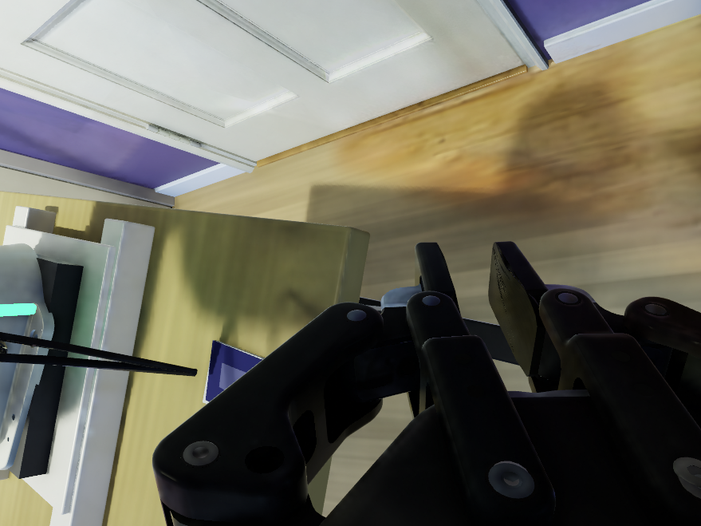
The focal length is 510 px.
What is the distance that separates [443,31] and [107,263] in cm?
85.0

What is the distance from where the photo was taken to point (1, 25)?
3.308 feet

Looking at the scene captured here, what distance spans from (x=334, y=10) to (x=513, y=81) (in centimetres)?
46.5

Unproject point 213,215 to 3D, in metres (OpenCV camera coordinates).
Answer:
(-0.120, -0.042, 0.458)

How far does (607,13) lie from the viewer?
1.002 metres

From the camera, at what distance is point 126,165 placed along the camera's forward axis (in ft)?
5.617

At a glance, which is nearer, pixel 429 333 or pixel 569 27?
pixel 429 333

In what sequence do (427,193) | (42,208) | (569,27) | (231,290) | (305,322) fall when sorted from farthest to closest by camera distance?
(427,193)
(569,27)
(42,208)
(231,290)
(305,322)

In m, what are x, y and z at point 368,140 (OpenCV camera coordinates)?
(0.053, -0.345, 1.452)

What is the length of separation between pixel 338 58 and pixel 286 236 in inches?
34.73

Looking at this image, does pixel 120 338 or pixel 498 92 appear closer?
pixel 120 338

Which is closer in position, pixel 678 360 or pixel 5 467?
pixel 678 360

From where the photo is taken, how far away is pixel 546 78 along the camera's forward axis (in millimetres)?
1156

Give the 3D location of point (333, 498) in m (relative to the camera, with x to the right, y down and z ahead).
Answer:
(-0.044, 0.632, 1.374)

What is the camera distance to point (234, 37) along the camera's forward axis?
105.9 cm

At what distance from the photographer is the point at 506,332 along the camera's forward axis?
149 mm

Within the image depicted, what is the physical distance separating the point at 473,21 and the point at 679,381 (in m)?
1.050

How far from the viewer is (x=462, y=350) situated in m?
0.095

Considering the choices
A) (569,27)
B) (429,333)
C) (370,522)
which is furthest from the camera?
(569,27)

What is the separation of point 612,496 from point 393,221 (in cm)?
130.3

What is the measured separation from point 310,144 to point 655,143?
0.932 metres

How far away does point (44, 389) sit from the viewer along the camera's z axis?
1.615 feet

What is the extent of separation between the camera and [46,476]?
0.501 m
